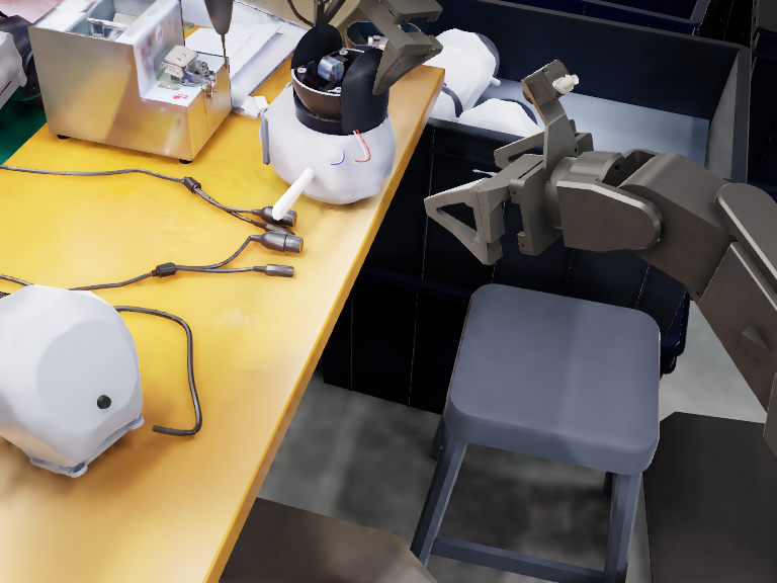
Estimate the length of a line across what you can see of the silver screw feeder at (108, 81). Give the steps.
Physical span ~ 21.6 cm
Endpoints: (38, 81), (230, 81)
Apparent span = 230 - 38 = 192 px
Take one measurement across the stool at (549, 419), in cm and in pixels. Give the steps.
Physical span ~ 41.4 cm
Endpoints: (518, 573), (574, 297)
Apparent span = sqrt((574 - 518)**2 + (573 - 297)**2) = 282 px
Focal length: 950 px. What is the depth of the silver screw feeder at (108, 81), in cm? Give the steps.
Depth = focal length * physical span / apparent span = 950 * 21.6 / 192 = 106.9 cm
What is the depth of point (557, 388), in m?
1.272
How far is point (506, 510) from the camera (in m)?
1.668
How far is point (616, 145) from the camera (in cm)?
162.9
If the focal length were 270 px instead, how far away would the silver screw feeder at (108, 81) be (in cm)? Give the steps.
Depth = focal length * physical span / apparent span = 270 * 21.6 / 192 = 30.4 cm
